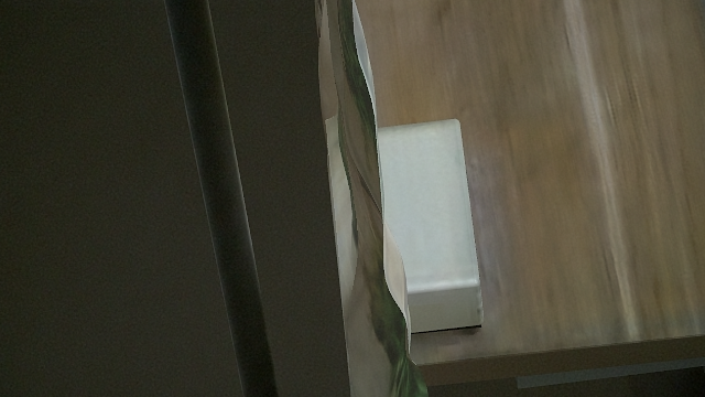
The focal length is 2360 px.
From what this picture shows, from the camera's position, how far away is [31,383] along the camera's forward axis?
256.3cm

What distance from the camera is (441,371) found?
4.821 feet

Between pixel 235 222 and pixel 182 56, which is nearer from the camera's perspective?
pixel 182 56

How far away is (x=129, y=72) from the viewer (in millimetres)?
2856

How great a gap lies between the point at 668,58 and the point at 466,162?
0.164 metres

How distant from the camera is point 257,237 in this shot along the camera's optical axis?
267.2 cm

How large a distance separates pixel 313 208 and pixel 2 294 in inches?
14.32

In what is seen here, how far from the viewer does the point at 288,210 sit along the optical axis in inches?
106.09

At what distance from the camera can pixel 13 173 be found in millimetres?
2763

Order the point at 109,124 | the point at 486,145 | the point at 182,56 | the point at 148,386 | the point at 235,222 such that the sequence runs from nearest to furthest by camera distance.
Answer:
the point at 182,56 → the point at 235,222 → the point at 486,145 → the point at 148,386 → the point at 109,124

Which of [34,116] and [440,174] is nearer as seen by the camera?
[440,174]

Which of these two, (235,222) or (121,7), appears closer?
(235,222)

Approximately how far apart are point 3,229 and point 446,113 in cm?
120.8

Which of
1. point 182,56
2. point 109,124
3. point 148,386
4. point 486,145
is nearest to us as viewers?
point 182,56

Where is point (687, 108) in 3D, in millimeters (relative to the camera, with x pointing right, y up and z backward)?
(225, 60, -1583)

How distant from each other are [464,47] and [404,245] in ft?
0.725

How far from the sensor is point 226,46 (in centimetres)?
287.1

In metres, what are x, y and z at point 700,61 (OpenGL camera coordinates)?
(0.237, 0.094, -1.610)

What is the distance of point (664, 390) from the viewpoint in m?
2.492

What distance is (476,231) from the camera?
5.015 ft

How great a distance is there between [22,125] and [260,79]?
28.9 centimetres

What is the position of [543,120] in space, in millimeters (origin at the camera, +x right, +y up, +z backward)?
(129, 52, -1586)

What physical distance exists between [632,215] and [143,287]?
118.9cm
